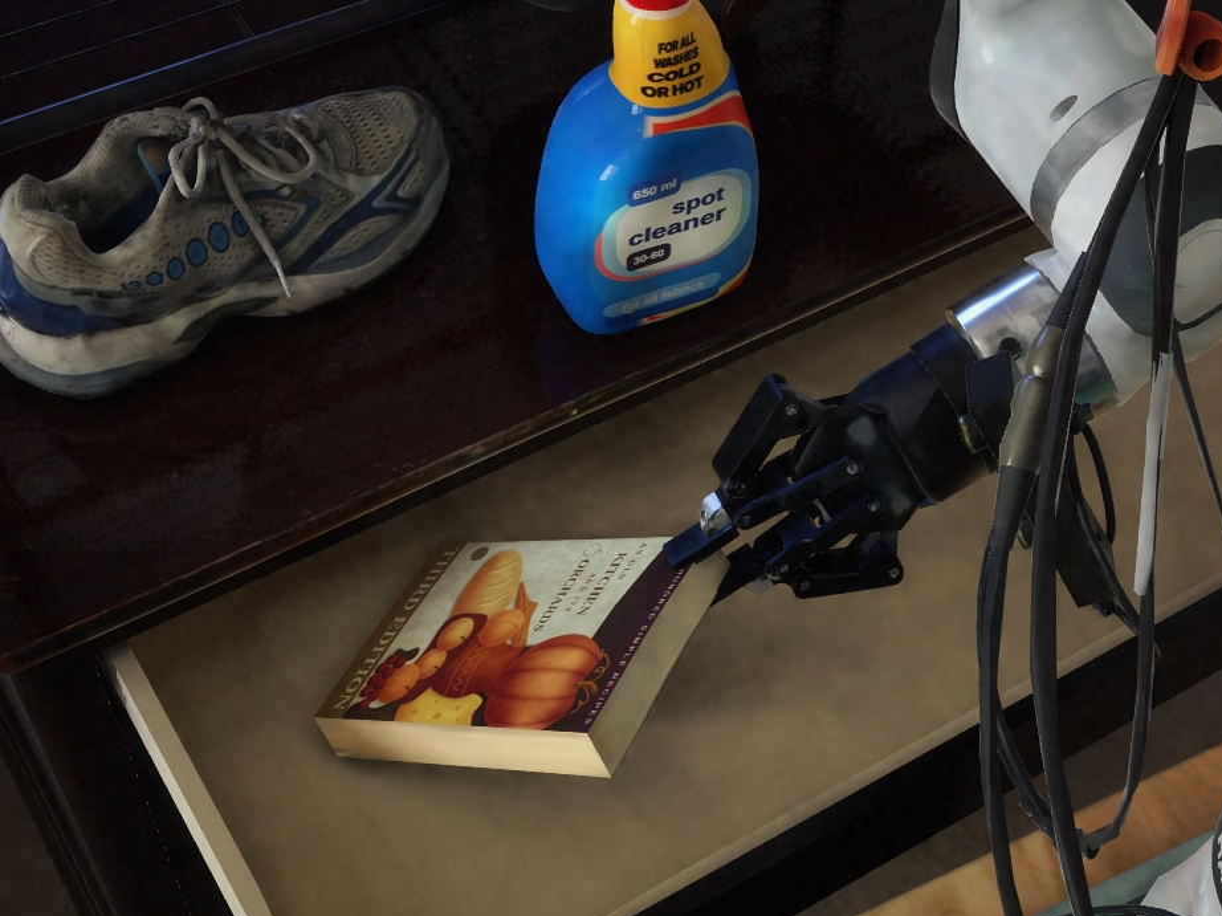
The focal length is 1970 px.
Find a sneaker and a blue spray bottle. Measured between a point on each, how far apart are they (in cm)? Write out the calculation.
Sneaker: at (122, 263), depth ≈ 99.2 cm
Blue spray bottle: at (634, 222), depth ≈ 101.0 cm
Difference across the image ≈ 25.8 cm
Depth difference = 101.0 − 99.2 = 1.8 cm
Straight-line distance = √(difference across the image² + depth difference²) = √(25.8² + 1.8²) = 25.9 cm
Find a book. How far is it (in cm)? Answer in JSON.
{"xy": [591, 640], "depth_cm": 97.0}
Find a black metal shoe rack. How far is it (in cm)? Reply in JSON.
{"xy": [130, 92], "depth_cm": 97.0}
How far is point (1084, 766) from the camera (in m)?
1.835
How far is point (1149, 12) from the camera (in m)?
1.261
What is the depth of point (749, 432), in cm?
95.8
